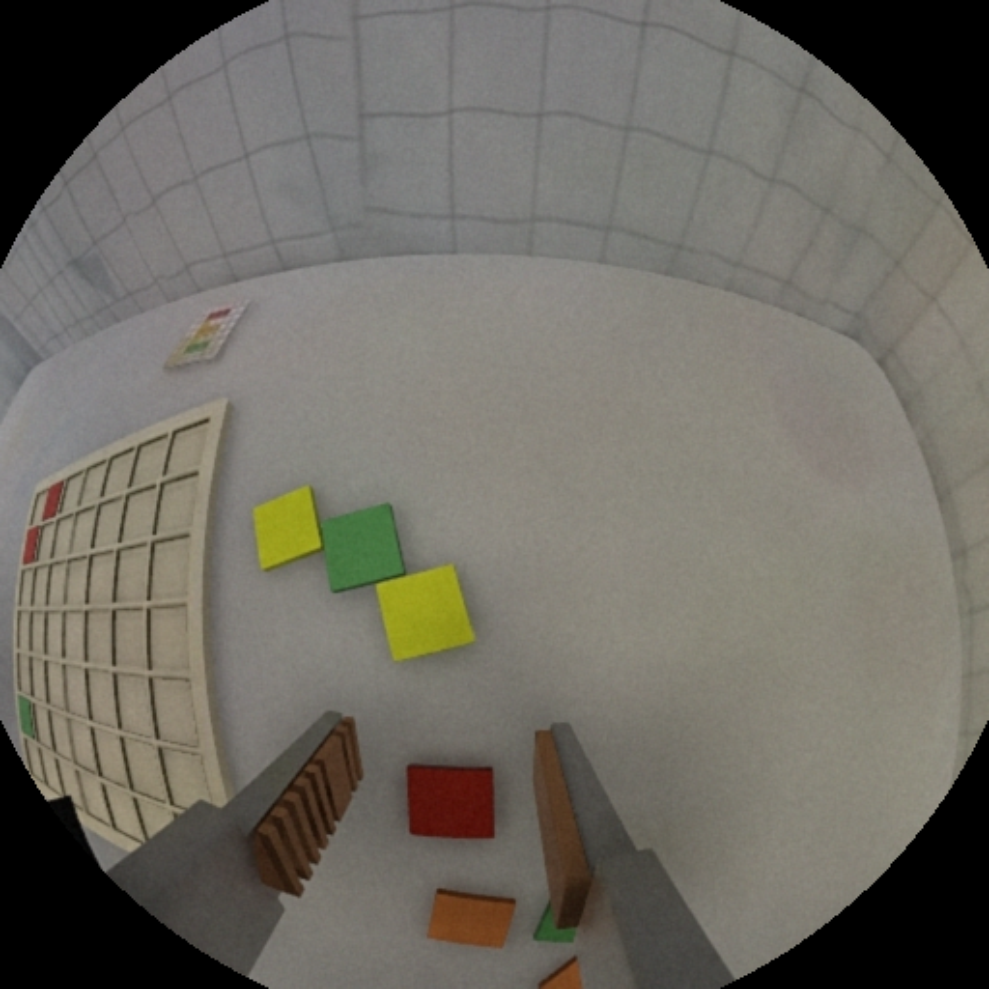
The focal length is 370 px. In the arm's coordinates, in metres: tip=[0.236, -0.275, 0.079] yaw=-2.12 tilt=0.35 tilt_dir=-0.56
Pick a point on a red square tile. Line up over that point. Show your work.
Red square tile: pixel (437, 812)
Going straight down, the gripper lands at: (459, 723)
Gap right in the image ~ -0.006 m
Gap up in the image ~ -0.030 m
Image right, in the arm's axes = (cos(yaw), sin(yaw)) = (cos(-2.12), sin(-2.12)) = (-0.522, -0.853)
Image up, in the arm's axes = (-sin(yaw), cos(yaw)) = (0.853, -0.522)
Move = gap right * image right + gap up * image up = -0.006 * (-0.522, -0.853) + (-0.030) * (0.853, -0.522) = (-0.022, 0.021) m
Goal = tip + move = (0.236, -0.275) + (-0.022, 0.021) = (0.214, -0.254) m
Distance to move = sqrt((-0.022)**2 + 0.021**2) = 0.030 m
Lined up before moving (within 0.02 m)? 0.030 >= 0.02, so no
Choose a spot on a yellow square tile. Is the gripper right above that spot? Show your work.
Yellow square tile: pixel (423, 597)
Going straight down, the gripper lands at: (459, 723)
Gap right in the image ~ -0.010 m
Gap up in the image ~ 0.038 m
Image right, in the arm's axes = (cos(yaw), sin(yaw)) = (cos(-2.12), sin(-2.12)) = (-0.522, -0.853)
Image up, in the arm's axes = (-sin(yaw), cos(yaw)) = (0.853, -0.522)
Move = gap right * image right + gap up * image up = -0.010 * (-0.522, -0.853) + 0.038 * (0.853, -0.522) = (0.038, -0.011) m
Goal = tip + move = (0.236, -0.275) + (0.038, -0.011) = (0.274, -0.286) m
Distance to move = sqrt(0.038**2 + (-0.011)**2) = 0.040 m
Lined up (within 0.02 m)? 0.040 >= 0.02, so no
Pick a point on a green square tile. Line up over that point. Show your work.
Green square tile: pixel (356, 561)
Going straight down, the gripper lands at: (459, 723)
Gap right in the image ~ -0.033 m
Gap up in the image ~ 0.049 m
Image right, in the arm's axes = (cos(yaw), sin(yaw)) = (cos(-2.12), sin(-2.12)) = (-0.522, -0.853)
Image up, in the arm's axes = (-sin(yaw), cos(yaw)) = (0.853, -0.522)
Move = gap right * image right + gap up * image up = -0.033 * (-0.522, -0.853) + 0.049 * (0.853, -0.522) = (0.059, 0.003) m
Goal = tip + move = (0.236, -0.275) + (0.059, 0.003) = (0.295, -0.272) m
Distance to move = sqrt(0.059**2 + 0.003**2) = 0.059 m
Lined up before moving (within 0.02 m)? 0.059 >= 0.02, so no
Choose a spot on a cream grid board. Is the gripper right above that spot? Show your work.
Cream grid board: pixel (140, 702)
Going straight down, the gripper lands at: (459, 723)
Gap right in the image ~ -0.133 m
Gap up in the image ~ -0.020 m (as if seen from straight overhead; perspective puts the point's pixel above the landing spot)
Image right, in the arm's axes = (cos(yaw), sin(yaw)) = (cos(-2.12), sin(-2.12)) = (-0.522, -0.853)
Image up, in the arm's axes = (-sin(yaw), cos(yaw)) = (0.853, -0.522)
Move = gap right * image right + gap up * image up = -0.133 * (-0.522, -0.853) + (-0.020) * (0.853, -0.522) = (0.052, 0.124) m
Goal = tip + move = (0.236, -0.275) + (0.052, 0.124) = (0.288, -0.151) m
Distance to move = sqrt(0.052**2 + 0.124**2) = 0.134 m
Lined up (within 0.02 m)? 0.134 >= 0.02, so no
